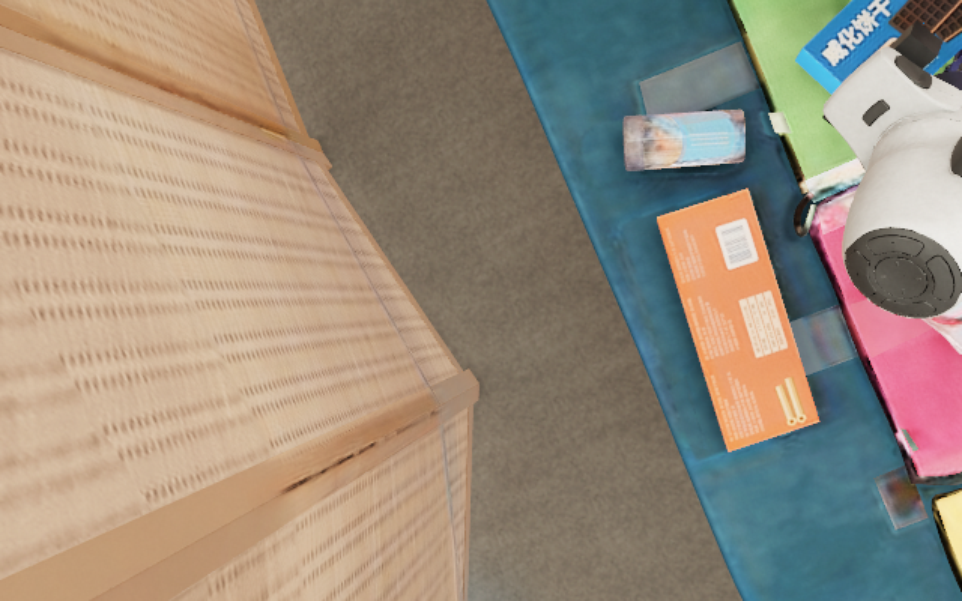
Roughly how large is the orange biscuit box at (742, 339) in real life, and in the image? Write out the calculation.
Actual size ≈ 23.1 cm
Endpoints: (701, 203), (773, 437)
Size in pixels = √((773 − 701)² + (437 − 203)²) = 245 px
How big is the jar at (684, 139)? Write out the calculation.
Actual size ≈ 9.3 cm
Endpoints: (643, 142), (745, 136)
Size in pixels = √((745 − 643)² + (142 − 136)²) = 102 px
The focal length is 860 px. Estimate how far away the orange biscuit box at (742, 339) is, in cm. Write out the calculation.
Distance = focal length × actual size / size in pixels = 860 × 23.1 / 245 = 81.1 cm
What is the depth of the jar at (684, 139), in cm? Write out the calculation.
Distance = focal length × actual size / size in pixels = 860 × 9.3 / 102 = 78.4 cm
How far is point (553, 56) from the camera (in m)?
0.889
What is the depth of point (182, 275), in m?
0.898
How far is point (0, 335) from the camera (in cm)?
61.0
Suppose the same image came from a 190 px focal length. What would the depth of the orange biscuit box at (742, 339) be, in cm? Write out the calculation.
Distance = focal length × actual size / size in pixels = 190 × 23.1 / 245 = 17.9 cm
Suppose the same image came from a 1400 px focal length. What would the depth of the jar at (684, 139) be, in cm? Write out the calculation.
Distance = focal length × actual size / size in pixels = 1400 × 9.3 / 102 = 127.6 cm
